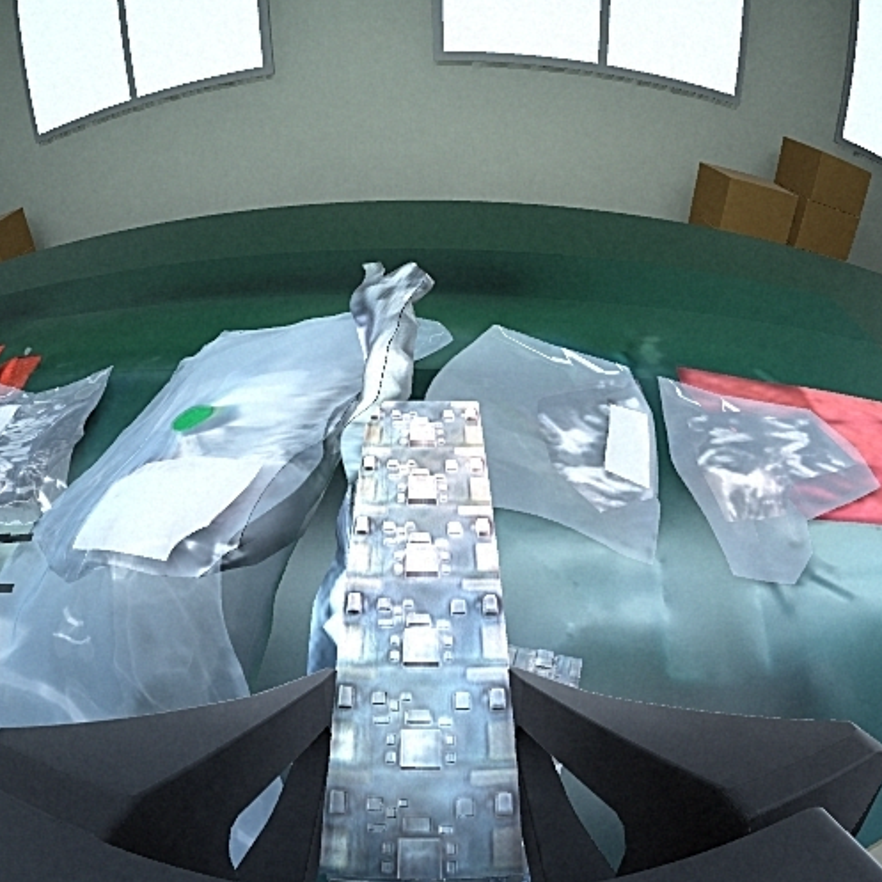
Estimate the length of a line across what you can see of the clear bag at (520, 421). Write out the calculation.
Real size ~ 15.5 cm
Edge pixels: (429, 387), (658, 473)
Size in the image = sqrt((658 - 429)**2 + (473 - 387)**2) = 245 px
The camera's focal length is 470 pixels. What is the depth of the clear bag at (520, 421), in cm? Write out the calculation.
Depth = focal length * real size / size in the image = 470 * 15.5 / 245 = 29.7 cm
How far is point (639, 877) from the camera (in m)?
0.017
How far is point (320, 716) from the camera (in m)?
0.072
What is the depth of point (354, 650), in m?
0.093
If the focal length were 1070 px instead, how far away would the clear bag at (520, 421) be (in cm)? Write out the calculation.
Depth = focal length * real size / size in the image = 1070 * 15.5 / 245 = 67.7 cm
